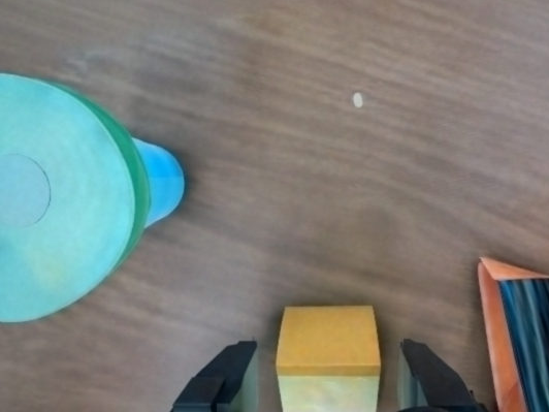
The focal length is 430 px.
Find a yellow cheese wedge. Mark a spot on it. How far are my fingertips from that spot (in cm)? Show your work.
Where the fingertips would meet: at (329, 371), depth ≈ 16.7 cm
Yellow cheese wedge: at (335, 363), depth ≈ 14.9 cm
Ahead = object depth - fingertip depth = 14.9 - 16.7 = -1.8 cm
Right of the fingertips ≈ 0.2 cm
Down from the fingertips ≈ -1.0 cm
Total distance = √(ahead² + right² + down²) = √((-1.8)² + 0.2² + (-1.0)²) = 2.1 cm
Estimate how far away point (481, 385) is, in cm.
18.4
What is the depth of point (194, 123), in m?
0.18
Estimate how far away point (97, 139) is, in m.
0.10
